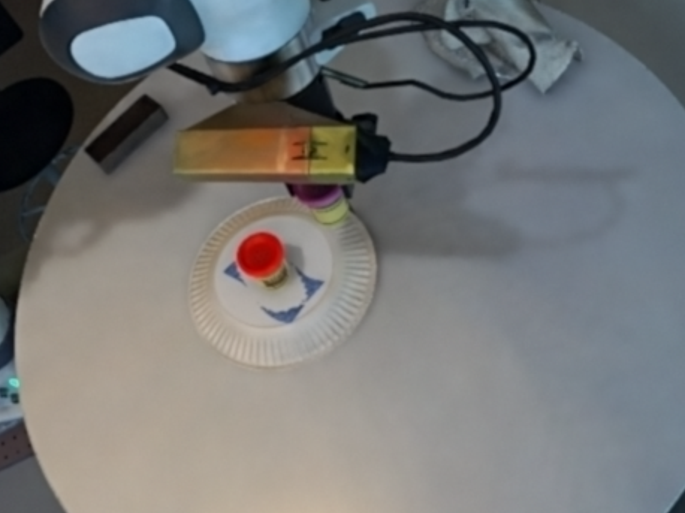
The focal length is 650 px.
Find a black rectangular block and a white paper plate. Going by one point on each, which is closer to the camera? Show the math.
Black rectangular block: at (120, 139), depth ≈ 91.1 cm
White paper plate: at (229, 329), depth ≈ 71.7 cm
Comparison: 71.7 < 91.1
Closer to the camera: white paper plate
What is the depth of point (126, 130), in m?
0.916
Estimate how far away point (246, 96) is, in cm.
46.9
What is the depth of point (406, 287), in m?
0.688
